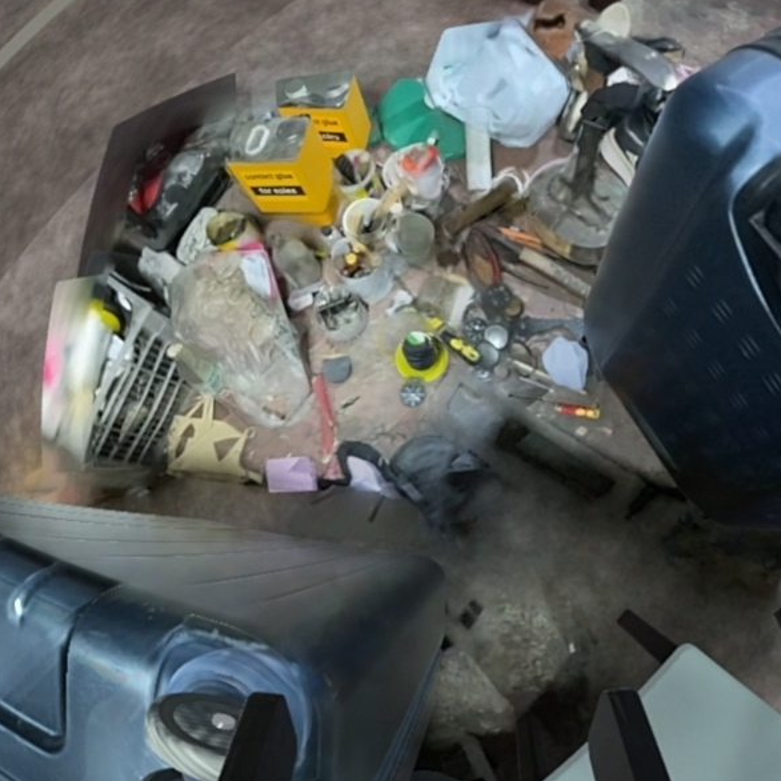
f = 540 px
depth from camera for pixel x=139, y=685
170 millimetres from the camera.
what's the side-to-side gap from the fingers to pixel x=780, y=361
256 millimetres to the right.
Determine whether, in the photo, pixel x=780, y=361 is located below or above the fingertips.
In the photo, pixel x=780, y=361 is above the fingertips.
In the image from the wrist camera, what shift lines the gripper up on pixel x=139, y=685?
You'd go 127 millimetres to the left and 87 millimetres down.
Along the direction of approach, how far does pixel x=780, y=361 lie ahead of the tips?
266 millimetres more.
